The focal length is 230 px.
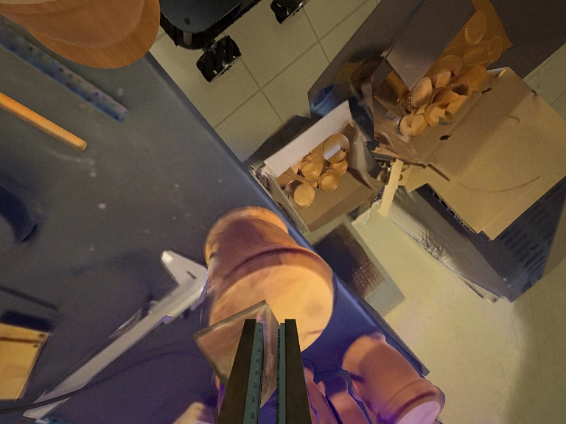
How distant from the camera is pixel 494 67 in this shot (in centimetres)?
101.7

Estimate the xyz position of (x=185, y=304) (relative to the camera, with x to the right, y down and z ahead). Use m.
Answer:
(-0.098, 0.093, 0.236)

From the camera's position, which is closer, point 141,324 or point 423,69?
point 141,324

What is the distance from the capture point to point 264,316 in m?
0.12

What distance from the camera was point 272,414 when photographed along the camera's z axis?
0.19 metres

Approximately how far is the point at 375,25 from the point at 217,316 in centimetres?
104.1

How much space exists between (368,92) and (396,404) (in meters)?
0.70

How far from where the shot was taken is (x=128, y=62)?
0.16 meters

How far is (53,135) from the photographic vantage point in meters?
0.16

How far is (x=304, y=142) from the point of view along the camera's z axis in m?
0.67

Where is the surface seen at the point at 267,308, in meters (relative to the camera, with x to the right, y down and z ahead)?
(-0.007, 0.046, 0.111)

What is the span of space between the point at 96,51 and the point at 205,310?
17.6 centimetres

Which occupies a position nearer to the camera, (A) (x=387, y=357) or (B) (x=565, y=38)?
(A) (x=387, y=357)

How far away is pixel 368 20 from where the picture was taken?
0.91 metres

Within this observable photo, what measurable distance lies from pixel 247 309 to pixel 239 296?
0.03 meters

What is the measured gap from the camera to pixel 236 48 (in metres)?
0.71

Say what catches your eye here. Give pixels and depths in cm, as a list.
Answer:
- cable [177,352]: 25.0 cm
- steel caliper [179,266]: 22.1 cm
- cardboard box [295,145]: 66.7 cm

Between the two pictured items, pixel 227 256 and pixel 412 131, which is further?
pixel 412 131
